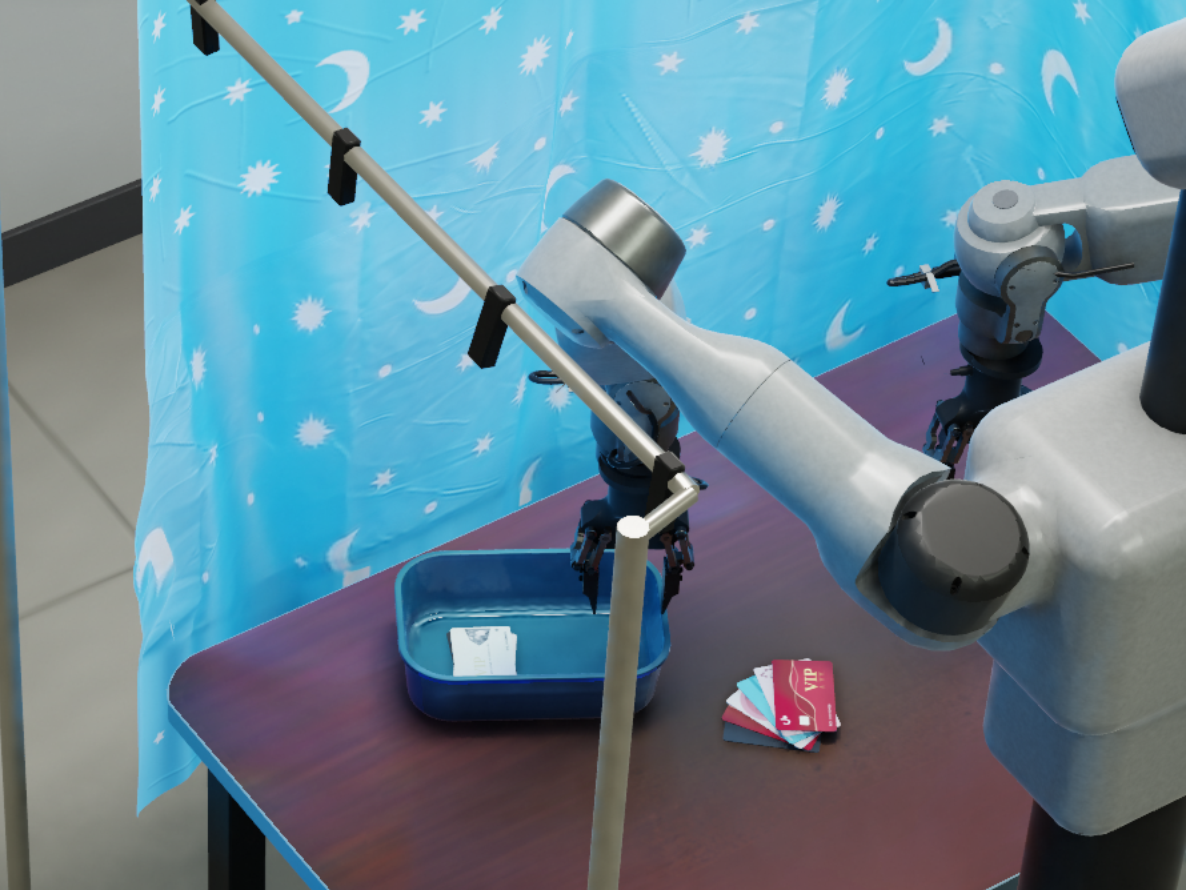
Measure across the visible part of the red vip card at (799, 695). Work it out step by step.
Real span ≈ 5.4 cm
Edges: (774, 697), (834, 693)
Span in pixels = √((834 - 774)² + (697 - 693)²) = 60 px
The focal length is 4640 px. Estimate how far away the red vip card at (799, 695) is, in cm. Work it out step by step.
Depth = focal length · real span / span in pixels = 4640 · 5.4 / 60 = 417.6 cm
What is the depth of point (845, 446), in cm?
343.1
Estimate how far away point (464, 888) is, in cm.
394.9
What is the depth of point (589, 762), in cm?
406.0
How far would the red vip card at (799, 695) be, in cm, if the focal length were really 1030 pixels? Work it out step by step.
Depth = focal length · real span / span in pixels = 1030 · 5.4 / 60 = 92.7 cm
